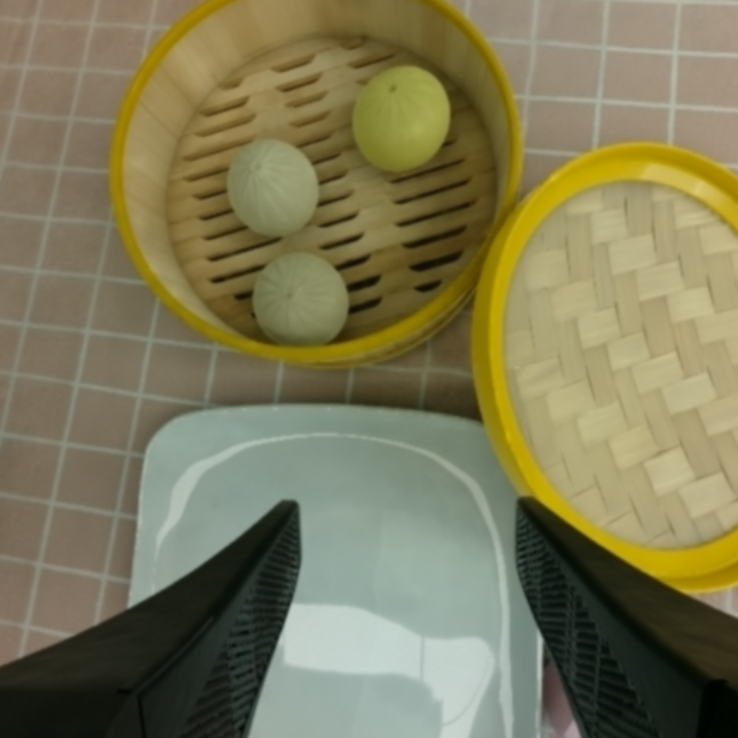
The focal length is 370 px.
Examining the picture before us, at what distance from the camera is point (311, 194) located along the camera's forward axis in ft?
0.673

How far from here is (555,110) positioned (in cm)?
23.2

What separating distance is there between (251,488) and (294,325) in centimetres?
11.8

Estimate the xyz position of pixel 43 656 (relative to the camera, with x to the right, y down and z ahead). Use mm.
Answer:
(-43, 38, 57)

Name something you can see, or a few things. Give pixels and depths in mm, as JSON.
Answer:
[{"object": "yellow steamed bun", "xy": [414, 96], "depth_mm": 182}, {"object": "bamboo steamer basket", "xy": [157, 168], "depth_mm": 234}, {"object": "bamboo steamer lid", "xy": [706, 449], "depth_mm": 195}]

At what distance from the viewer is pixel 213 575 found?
7.9 centimetres

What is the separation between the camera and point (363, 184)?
224 millimetres

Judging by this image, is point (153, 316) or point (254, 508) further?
point (153, 316)

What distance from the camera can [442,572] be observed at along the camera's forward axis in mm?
228

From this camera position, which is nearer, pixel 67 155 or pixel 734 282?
pixel 734 282

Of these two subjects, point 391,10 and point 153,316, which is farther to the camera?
point 153,316

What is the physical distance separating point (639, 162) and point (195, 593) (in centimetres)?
26.1

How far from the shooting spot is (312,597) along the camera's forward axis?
240 mm

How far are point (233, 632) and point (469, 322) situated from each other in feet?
0.667

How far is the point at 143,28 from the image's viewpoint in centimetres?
28.2

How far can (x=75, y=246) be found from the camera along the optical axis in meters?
0.283

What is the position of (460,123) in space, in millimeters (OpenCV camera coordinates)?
(58, -154, 216)

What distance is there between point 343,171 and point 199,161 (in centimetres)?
9.5
